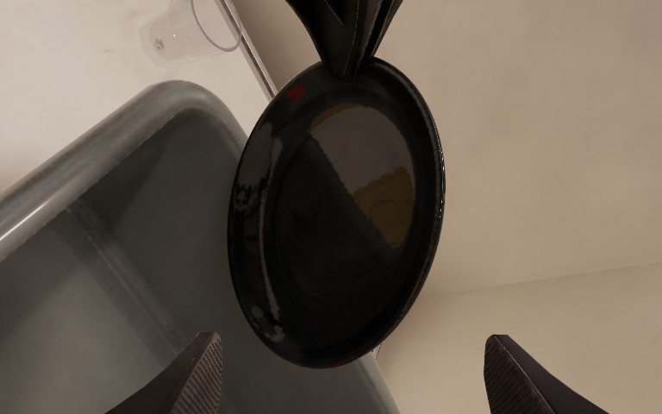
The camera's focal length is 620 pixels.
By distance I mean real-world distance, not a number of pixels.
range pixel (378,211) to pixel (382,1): 4 in.
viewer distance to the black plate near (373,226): 11 in.
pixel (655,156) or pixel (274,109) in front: Pixel (274,109).
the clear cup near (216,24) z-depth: 23 in.
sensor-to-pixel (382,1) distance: 10 in.
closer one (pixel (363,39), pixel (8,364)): Pixel (363,39).
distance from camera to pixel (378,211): 11 in.
